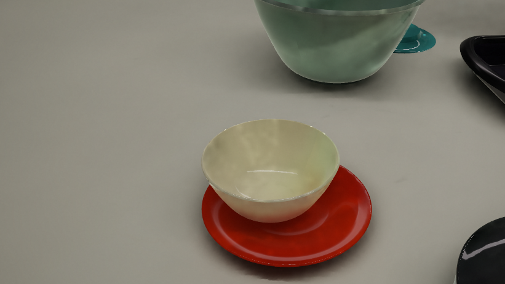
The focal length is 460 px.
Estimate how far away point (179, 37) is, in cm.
52.8
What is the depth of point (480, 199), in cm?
30.8
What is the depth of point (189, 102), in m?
0.403
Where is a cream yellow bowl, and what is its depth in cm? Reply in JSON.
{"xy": [246, 171], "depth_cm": 30.3}
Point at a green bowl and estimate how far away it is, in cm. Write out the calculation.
Pixel: (317, 33)
Edges: (262, 23), (411, 23)
Apparent size = 411 - 262 = 149 px
Actual size ≈ 13.0 cm
Distance = focal length × actual size / apparent size = 460 × 13.0 / 149 = 40.1 cm
